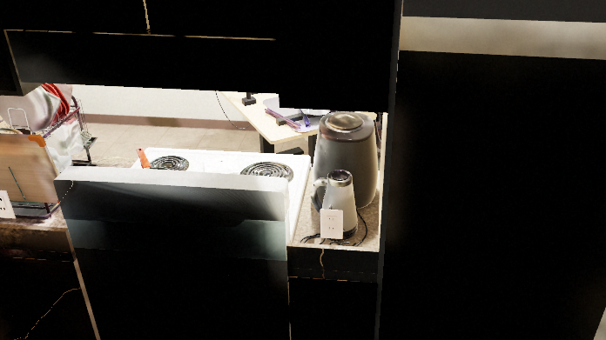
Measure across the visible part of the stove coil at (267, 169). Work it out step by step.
True size: about 15.0 cm
Endpoints: (251, 168), (285, 171)
Size in the image = sqrt((285 - 251)^2 + (171 - 168)^2) = 34 px
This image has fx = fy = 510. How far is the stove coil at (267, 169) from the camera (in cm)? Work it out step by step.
Depth = focal length * true size / size in the image = 510 * 15.0 / 34 = 225.0 cm
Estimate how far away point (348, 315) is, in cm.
180.9
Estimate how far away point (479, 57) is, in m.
1.338
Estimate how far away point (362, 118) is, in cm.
202.0
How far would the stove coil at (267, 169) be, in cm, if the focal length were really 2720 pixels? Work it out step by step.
Depth = focal length * true size / size in the image = 2720 * 15.0 / 34 = 1200.0 cm
